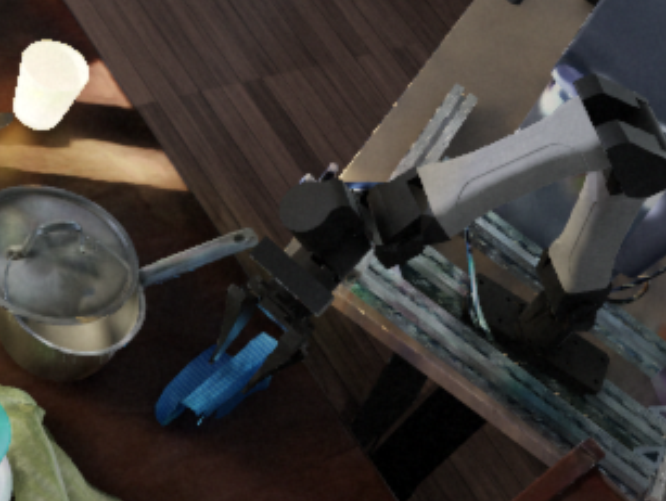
Range to the silver lid located at x=42, y=267?
(1) 1.5m
(2) 1.0m
Answer: (1)
How far off is the spot at x=415, y=393 from whoever took this picture?
(1) 5.4m
(2) 11.6m
(3) 2.6m
(4) 24.6m
Answer: (3)
Along the viewing direction, how far away is the spot at x=272, y=463?
(1) 1.5m
(2) 0.5m
(3) 0.7m
(4) 1.1m
Answer: (1)
